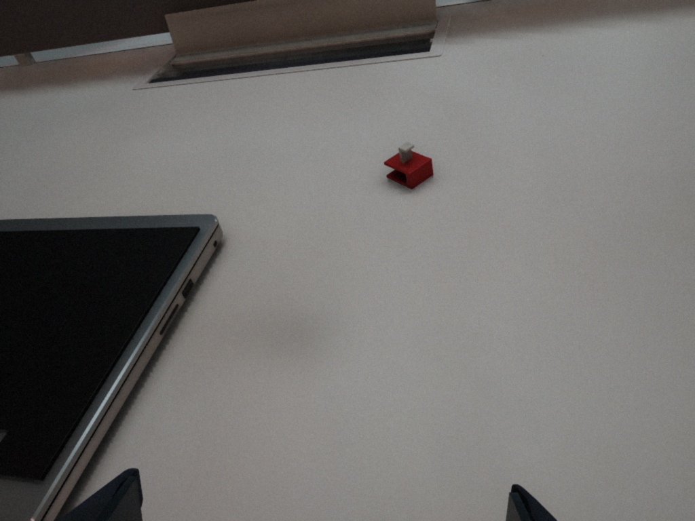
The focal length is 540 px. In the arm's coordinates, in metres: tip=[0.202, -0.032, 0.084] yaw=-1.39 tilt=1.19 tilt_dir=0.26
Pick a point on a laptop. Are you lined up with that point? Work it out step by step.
Laptop: at (15, 502)
Spot straight below the gripper: below the picture
Offset right in the picture: about -0.180 m
Offset up in the picture: about 0.059 m
Picture right, in the arm's axes = (cos(yaw), sin(yaw)) = (cos(-1.39), sin(-1.39)) = (0.180, -0.984)
Picture up, in the arm's axes = (-sin(yaw), cos(yaw)) = (0.984, 0.180)
Move = offset right * picture right + offset up * picture up = -0.180 * (0.180, -0.984) + 0.059 * (0.984, 0.180) = (0.026, 0.188) m
Target = tip + move = (0.202, -0.032) + (0.026, 0.188) = (0.228, 0.156) m
Length of the move = sqrt(0.026^2 + 0.188^2) = 0.190 m
Lined up (within 0.02 m)? 0.190 >= 0.02, so no
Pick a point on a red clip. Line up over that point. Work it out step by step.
Red clip: at (418, 171)
Spot straight below the gripper: below the picture
Offset right in the picture: about 0.020 m
Offset up in the picture: about 0.301 m
Picture right, in the arm's axes = (cos(yaw), sin(yaw)) = (cos(-1.39), sin(-1.39)) = (0.180, -0.984)
Picture up, in the arm's axes = (-sin(yaw), cos(yaw)) = (0.984, 0.180)
Move = offset right * picture right + offset up * picture up = 0.020 * (0.180, -0.984) + 0.301 * (0.984, 0.180) = (0.300, 0.035) m
Target = tip + move = (0.202, -0.032) + (0.300, 0.035) = (0.502, 0.003) m
Length of the move = sqrt(0.300^2 + 0.035^2) = 0.302 m
Lined up already (within 0.02 m)? 0.302 >= 0.02, so no
